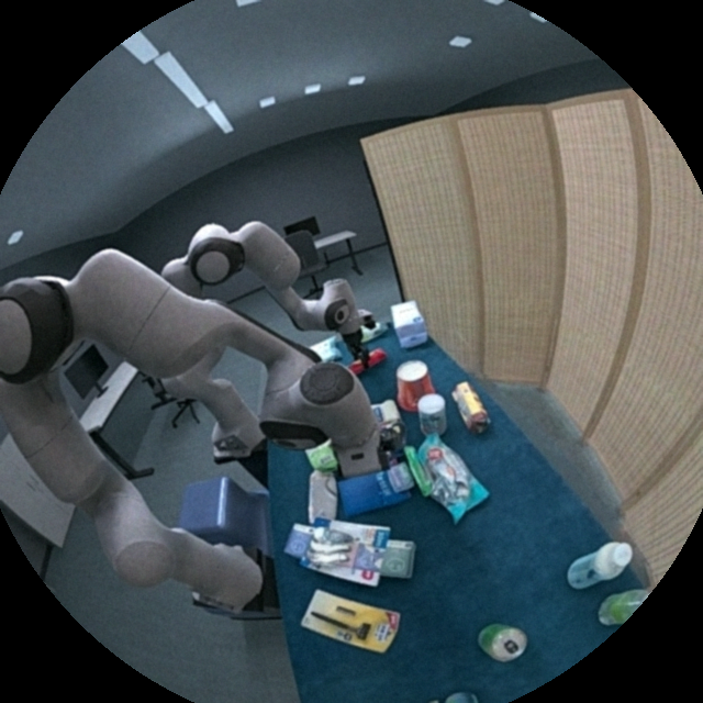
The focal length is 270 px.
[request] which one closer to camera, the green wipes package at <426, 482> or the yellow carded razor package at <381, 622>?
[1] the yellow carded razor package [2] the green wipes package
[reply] 1
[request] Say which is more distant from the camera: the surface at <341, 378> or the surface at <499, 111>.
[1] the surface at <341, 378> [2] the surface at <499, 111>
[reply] 2
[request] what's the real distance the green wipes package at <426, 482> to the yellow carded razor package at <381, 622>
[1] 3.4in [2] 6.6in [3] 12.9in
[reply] 3
